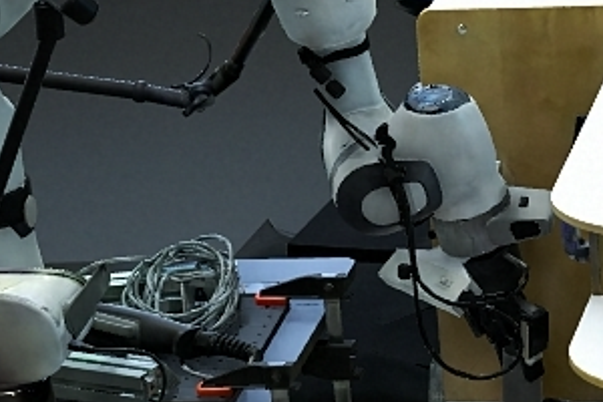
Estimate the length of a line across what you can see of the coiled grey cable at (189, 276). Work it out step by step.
Actual size ≈ 11.5 cm
Edges: (142, 262), (239, 291)
Size in the image = √((239 − 142)² + (291 − 262)²) = 101 px
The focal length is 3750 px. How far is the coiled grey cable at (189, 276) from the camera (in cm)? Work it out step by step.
Distance = focal length × actual size ÷ size in the image = 3750 × 11.5 ÷ 101 = 427.0 cm
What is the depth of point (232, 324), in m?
4.049
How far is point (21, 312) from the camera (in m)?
3.768
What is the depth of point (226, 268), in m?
4.095
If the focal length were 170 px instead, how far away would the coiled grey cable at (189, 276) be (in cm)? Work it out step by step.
Distance = focal length × actual size ÷ size in the image = 170 × 11.5 ÷ 101 = 19.4 cm
